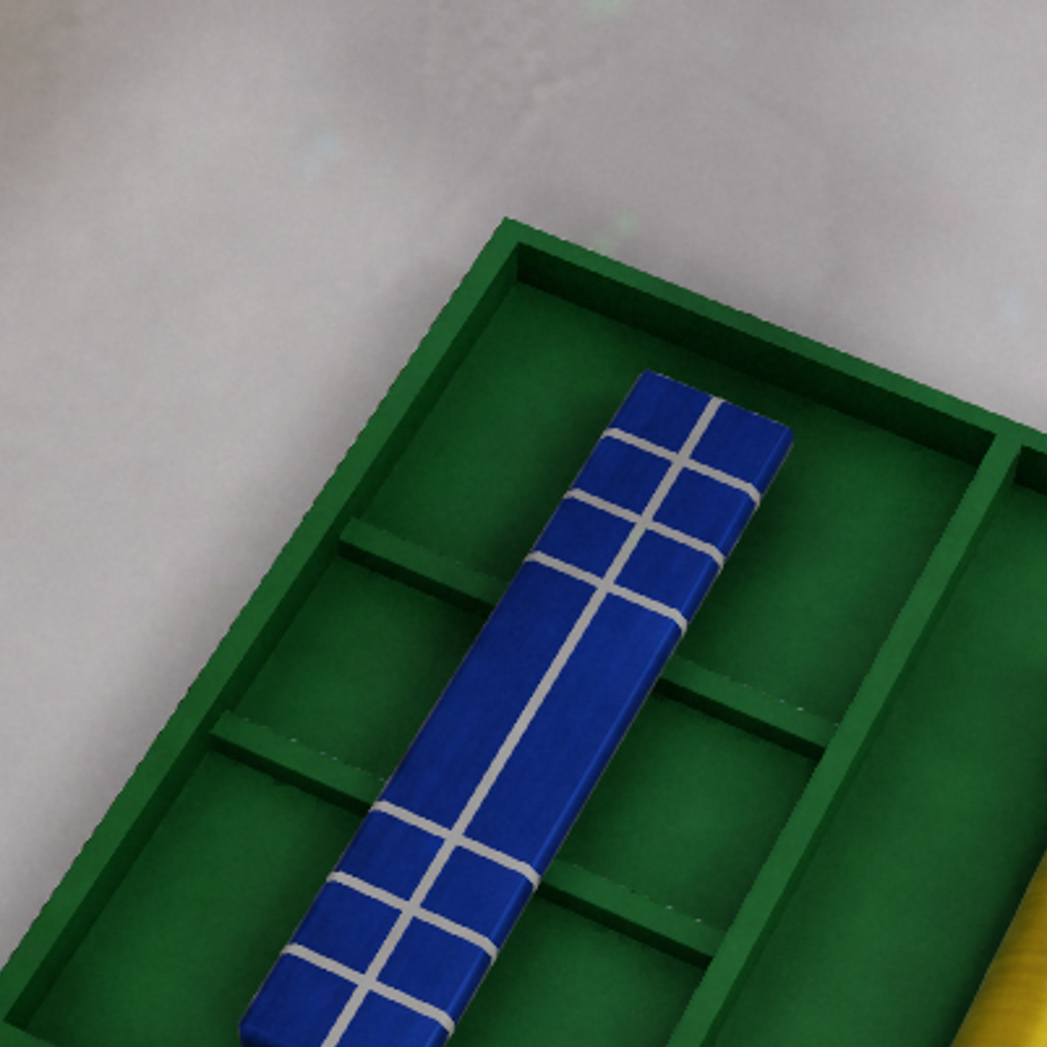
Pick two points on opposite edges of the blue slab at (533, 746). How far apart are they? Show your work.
Real size ≈ 1.6 cm
Endpoints: (441, 693), (597, 784)
Size in the image = √((597 − 441)² + (784 − 693)²) = 181 px
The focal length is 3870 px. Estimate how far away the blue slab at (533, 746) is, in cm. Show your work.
Distance = focal length × real size ÷ size in the image = 3870 × 1.6 ÷ 181 = 34.2 cm
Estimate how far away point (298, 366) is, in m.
0.375
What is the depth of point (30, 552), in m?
0.361
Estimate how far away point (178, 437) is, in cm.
37.0
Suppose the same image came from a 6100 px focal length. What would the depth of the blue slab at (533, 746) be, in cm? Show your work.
Distance = focal length × real size ÷ size in the image = 6100 × 1.6 ÷ 181 = 53.9 cm
